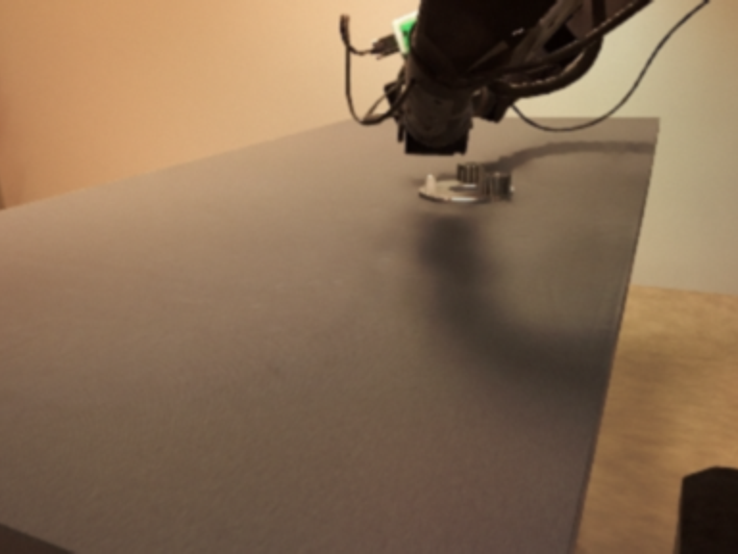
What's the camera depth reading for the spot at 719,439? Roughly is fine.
188 centimetres
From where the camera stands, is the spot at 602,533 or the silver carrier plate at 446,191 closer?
the silver carrier plate at 446,191
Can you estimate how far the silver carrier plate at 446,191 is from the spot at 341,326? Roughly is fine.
47 centimetres
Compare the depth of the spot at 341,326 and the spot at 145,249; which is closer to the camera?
the spot at 341,326
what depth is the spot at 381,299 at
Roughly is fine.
57 centimetres
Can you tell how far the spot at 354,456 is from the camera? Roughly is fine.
35 centimetres
